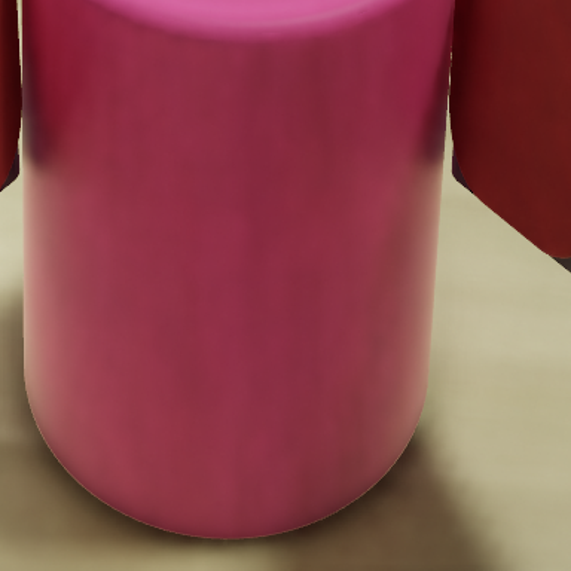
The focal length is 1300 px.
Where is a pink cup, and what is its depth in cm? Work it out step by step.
Pixel: (186, 308)
Edge pixels: (22, 151), (444, 151)
Apparent size = 444 − 22 = 422 px
True size ≈ 4.6 cm
Distance = focal length × true size ÷ apparent size = 1300 × 4.6 ÷ 422 = 14.2 cm
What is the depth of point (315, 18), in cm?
11.4
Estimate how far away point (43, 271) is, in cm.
15.3
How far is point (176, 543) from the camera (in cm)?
17.2
